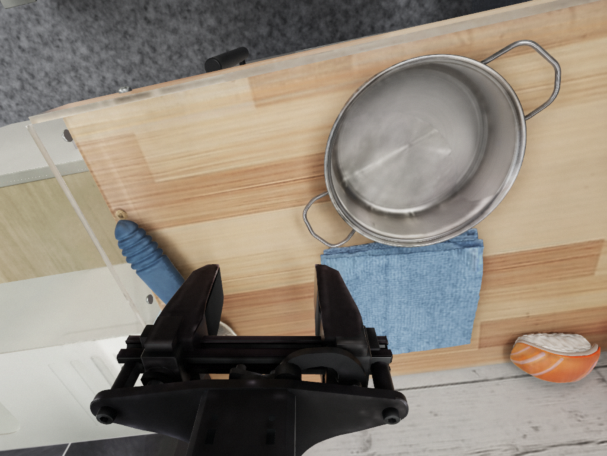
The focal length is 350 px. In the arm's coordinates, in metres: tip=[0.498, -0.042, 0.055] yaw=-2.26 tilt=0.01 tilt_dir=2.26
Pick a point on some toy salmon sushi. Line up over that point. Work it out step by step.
Toy salmon sushi: pixel (556, 361)
Spot straight below the gripper: (277, 218)
Gap right in the picture: about 0.198 m
Gap up in the picture: about -0.101 m
Picture right, in the arm's axes = (cos(yaw), sin(yaw)) = (cos(-2.26), sin(-2.26)) = (-0.636, -0.772)
Picture up, in the arm's axes = (-sin(yaw), cos(yaw)) = (0.772, -0.636)
Move = gap right * picture right + gap up * picture up = 0.198 * (-0.636, -0.772) + (-0.101) * (0.772, -0.636) = (-0.204, -0.089) m
New position = tip + move = (0.498, -0.042) + (-0.204, -0.089) = (0.294, -0.131) m
Length of the move = sqrt((-0.204)^2 + (-0.089)^2) = 0.223 m
Lined up to begin with (within 0.02 m)? 0.223 >= 0.02, so no
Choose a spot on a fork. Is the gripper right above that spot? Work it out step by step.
Fork: pixel (159, 271)
Spot straight below the gripper: (277, 218)
Gap right in the picture: about -0.076 m
Gap up in the picture: about -0.030 m
Picture right, in the arm's axes = (cos(yaw), sin(yaw)) = (cos(-2.26), sin(-2.26)) = (-0.636, -0.772)
Picture up, in the arm's axes = (-sin(yaw), cos(yaw)) = (0.772, -0.636)
Move = gap right * picture right + gap up * picture up = -0.076 * (-0.636, -0.772) + (-0.030) * (0.772, -0.636) = (0.025, 0.078) m
New position = tip + move = (0.498, -0.042) + (0.025, 0.078) = (0.523, 0.036) m
Length of the move = sqrt(0.025^2 + 0.078^2) = 0.082 m
Lined up (within 0.02 m)? 0.082 >= 0.02, so no
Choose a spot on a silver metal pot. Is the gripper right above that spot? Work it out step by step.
Silver metal pot: pixel (404, 167)
Spot straight below the gripper: (277, 218)
Gap right in the picture: about 0.075 m
Gap up in the picture: about 0.036 m
Picture right, in the arm's axes = (cos(yaw), sin(yaw)) = (cos(-2.26), sin(-2.26)) = (-0.636, -0.772)
Picture up, in the arm's axes = (-sin(yaw), cos(yaw)) = (0.772, -0.636)
Move = gap right * picture right + gap up * picture up = 0.075 * (-0.636, -0.772) + 0.036 * (0.772, -0.636) = (-0.020, -0.081) m
New position = tip + move = (0.498, -0.042) + (-0.020, -0.081) = (0.478, -0.123) m
Length of the move = sqrt((-0.020)^2 + (-0.081)^2) = 0.083 m
Lined up (within 0.02 m)? 0.083 >= 0.02, so no
